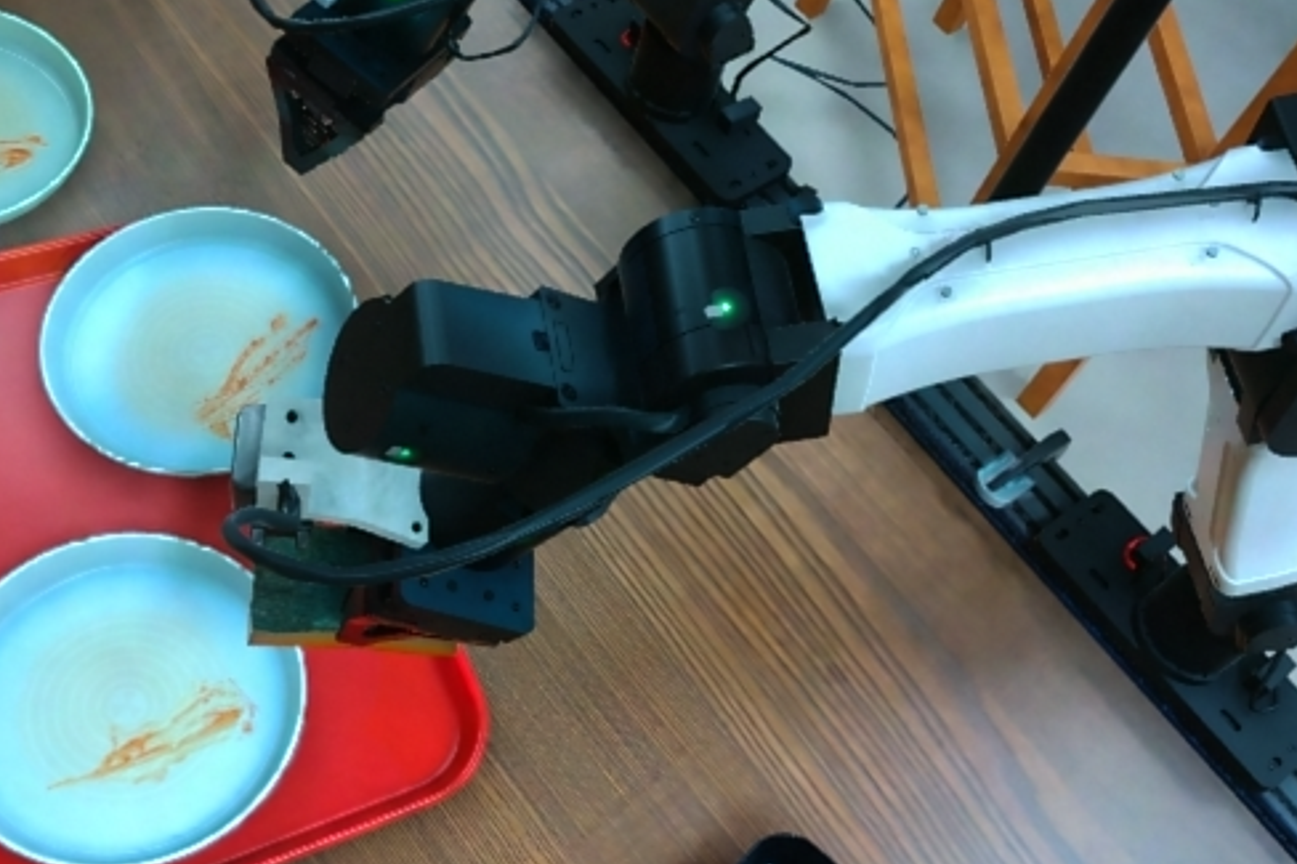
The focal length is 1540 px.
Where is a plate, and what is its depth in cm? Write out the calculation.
Location: (70, 766)
Opposite edges: (25, 564), (206, 845)
Apparent span = √((206 - 25)² + (845 - 564)²) = 334 px
True span ≈ 18.1 cm
Distance from the camera = focal length × true span / apparent span = 1540 × 18.1 / 334 = 83.5 cm
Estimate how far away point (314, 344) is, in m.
0.93
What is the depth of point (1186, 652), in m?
0.90
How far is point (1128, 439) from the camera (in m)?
2.00
